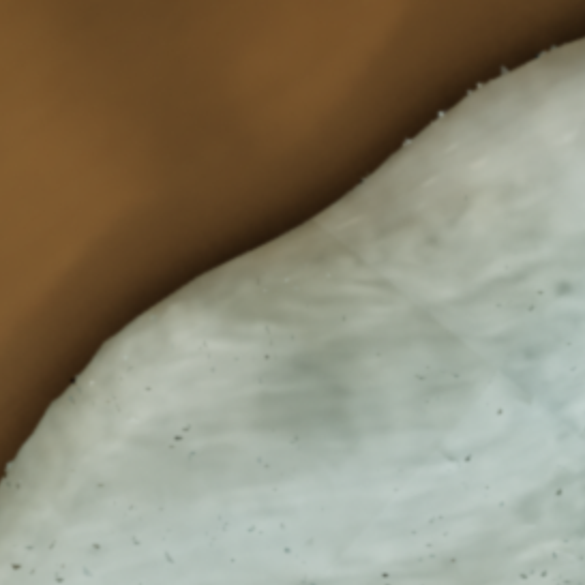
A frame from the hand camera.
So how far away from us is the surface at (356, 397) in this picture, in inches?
Roughly 7.2 inches from the viewpoint.
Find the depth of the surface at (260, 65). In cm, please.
That's 19.7 centimetres.
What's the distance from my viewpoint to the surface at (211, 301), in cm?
18.8 centimetres, roughly.
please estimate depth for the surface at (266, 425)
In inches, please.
It's roughly 7.4 inches from the lens.
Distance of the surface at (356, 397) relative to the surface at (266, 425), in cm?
1.3 centimetres
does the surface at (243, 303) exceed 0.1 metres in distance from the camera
yes
